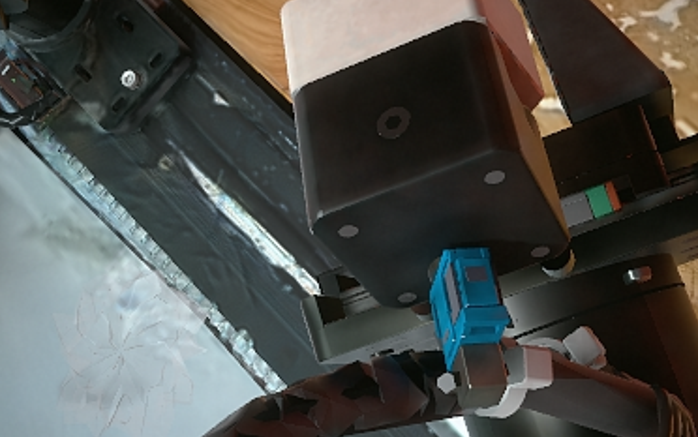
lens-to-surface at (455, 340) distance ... 15 cm.
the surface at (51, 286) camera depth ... 71 cm.
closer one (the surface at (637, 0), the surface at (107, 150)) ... The surface at (637, 0).
